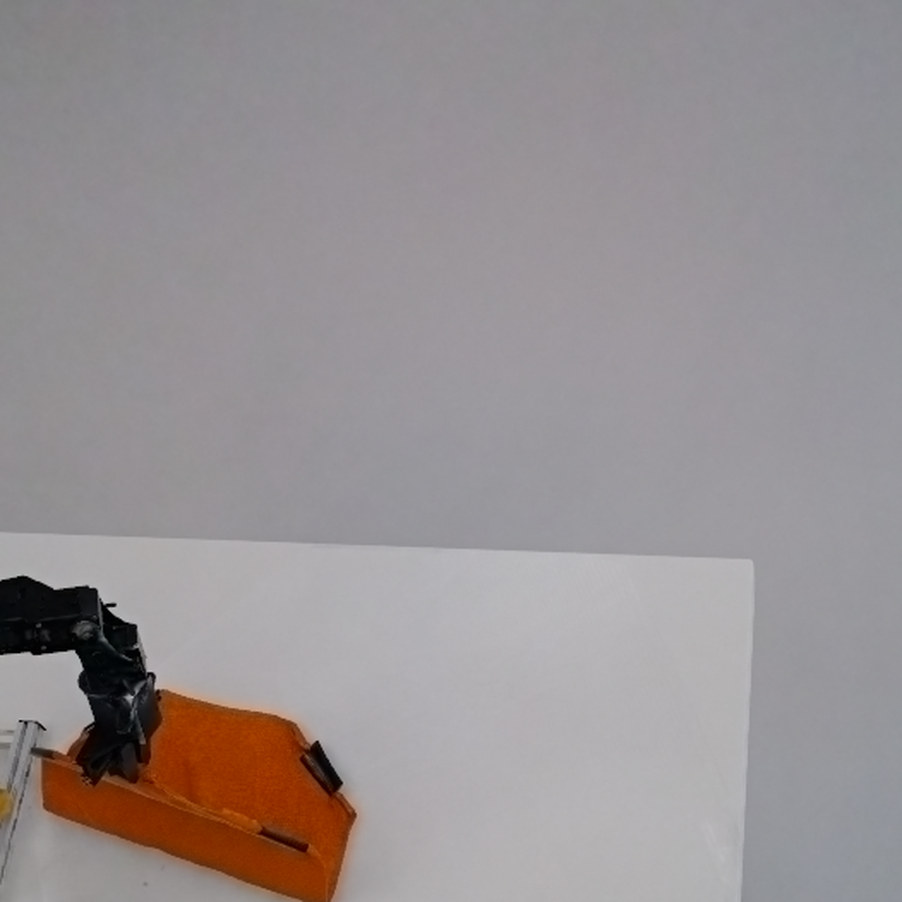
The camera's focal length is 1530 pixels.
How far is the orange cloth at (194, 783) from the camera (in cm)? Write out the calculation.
True size ≈ 14.7 cm
Edge pixels: (170, 855), (222, 706)
Apparent size = sqrt((222 - 170)^2 + (855 - 706)^2) = 158 px
Depth = focal length * true size / apparent size = 1530 * 14.7 / 158 = 142.3 cm
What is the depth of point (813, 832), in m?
1.923
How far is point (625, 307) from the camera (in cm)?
242.0
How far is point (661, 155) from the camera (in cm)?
256.2
